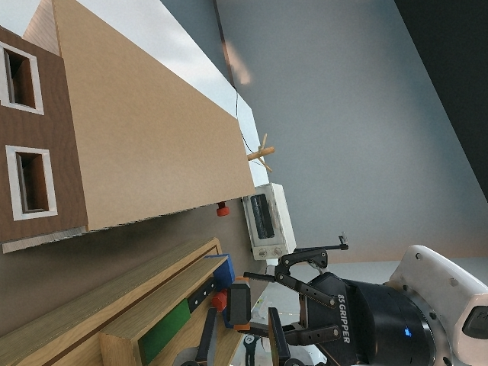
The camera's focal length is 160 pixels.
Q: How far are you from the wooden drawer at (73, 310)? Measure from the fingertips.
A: About 27.7 centimeters.
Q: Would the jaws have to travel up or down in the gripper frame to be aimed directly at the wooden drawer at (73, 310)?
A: Down.
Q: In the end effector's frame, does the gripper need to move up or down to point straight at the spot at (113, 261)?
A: Down.
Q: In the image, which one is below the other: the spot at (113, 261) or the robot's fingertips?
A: The robot's fingertips.
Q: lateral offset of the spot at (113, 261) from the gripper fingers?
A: Left 26.7 centimeters.
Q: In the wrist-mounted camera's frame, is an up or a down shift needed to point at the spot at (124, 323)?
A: Down.
